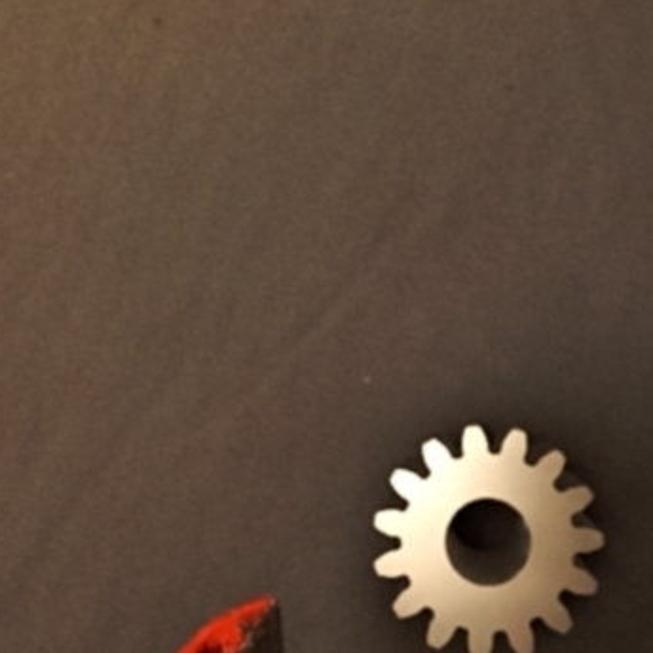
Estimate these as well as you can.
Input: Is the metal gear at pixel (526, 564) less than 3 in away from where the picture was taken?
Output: no
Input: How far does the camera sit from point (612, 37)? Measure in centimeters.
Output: It's roughly 14.1 cm from the lens.
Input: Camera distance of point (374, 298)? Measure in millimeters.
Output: Estimated at 147 mm.
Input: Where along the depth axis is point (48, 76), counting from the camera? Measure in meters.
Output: Around 0.171 m.
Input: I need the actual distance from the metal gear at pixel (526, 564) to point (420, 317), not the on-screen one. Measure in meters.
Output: Straight line: 0.059 m.
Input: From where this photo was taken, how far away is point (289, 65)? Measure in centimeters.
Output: I'd estimate 15.8 cm.
